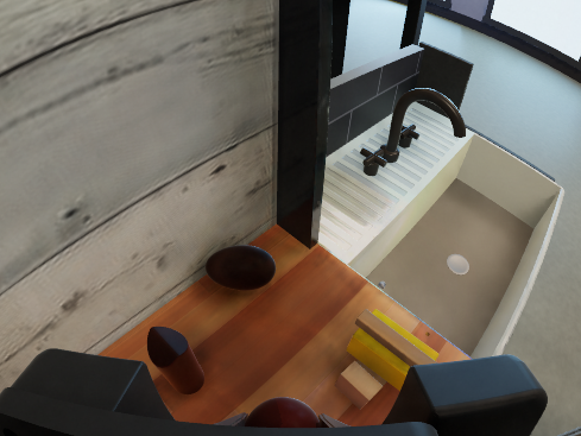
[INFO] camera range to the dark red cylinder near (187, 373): 218 millimetres
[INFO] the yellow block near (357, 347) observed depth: 249 millimetres
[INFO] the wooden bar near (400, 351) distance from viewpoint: 227 millimetres
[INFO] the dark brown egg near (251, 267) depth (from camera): 288 millimetres
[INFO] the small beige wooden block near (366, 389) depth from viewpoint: 230 millimetres
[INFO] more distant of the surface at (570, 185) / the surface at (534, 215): the surface at (570, 185)
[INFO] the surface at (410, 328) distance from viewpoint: 294 millimetres
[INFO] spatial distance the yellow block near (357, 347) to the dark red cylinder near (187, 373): 120 millimetres
